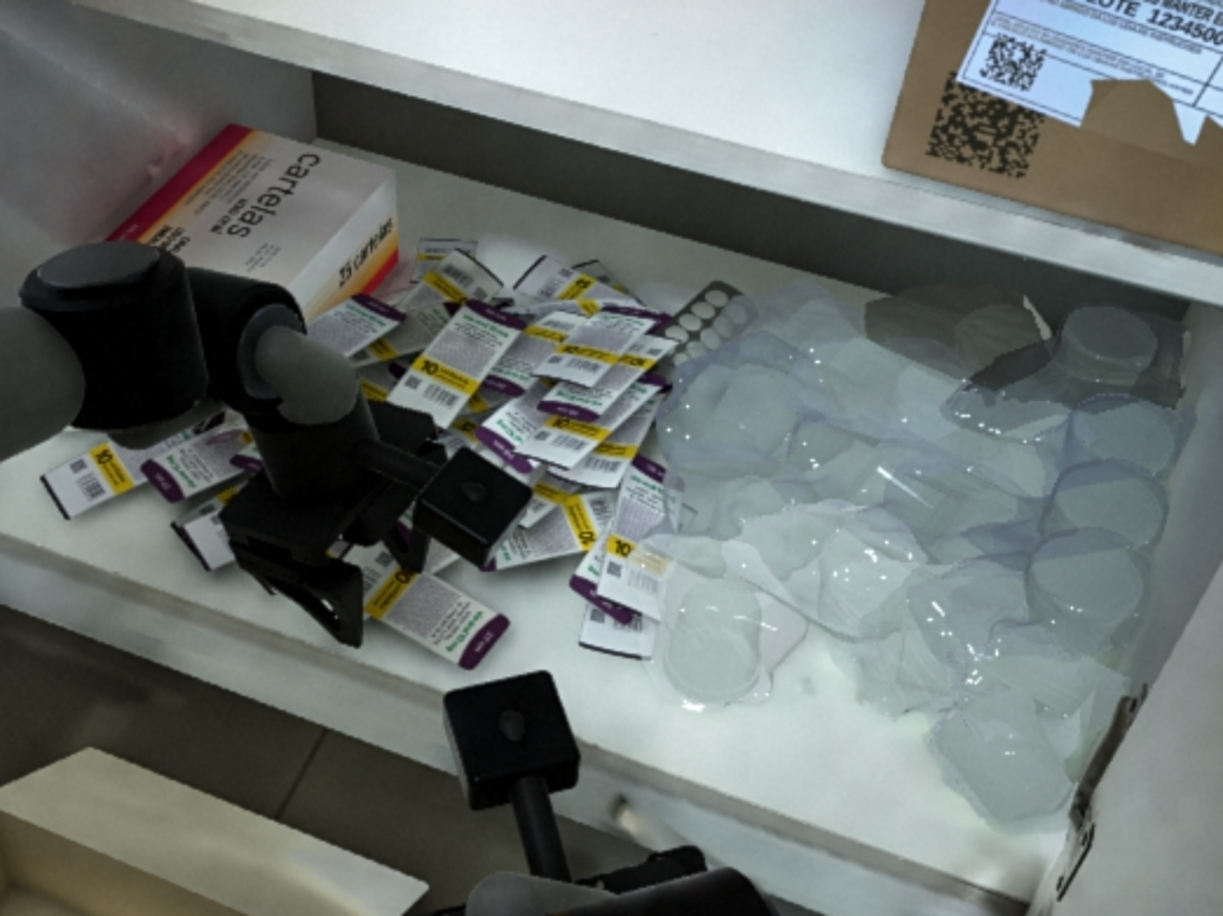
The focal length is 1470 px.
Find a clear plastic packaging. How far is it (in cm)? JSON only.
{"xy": [1043, 696], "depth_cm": 69.6}
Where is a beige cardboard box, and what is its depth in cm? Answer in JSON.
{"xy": [132, 860], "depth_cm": 76.4}
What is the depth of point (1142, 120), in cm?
50.1
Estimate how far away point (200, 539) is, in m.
0.828
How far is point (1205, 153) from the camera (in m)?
0.500
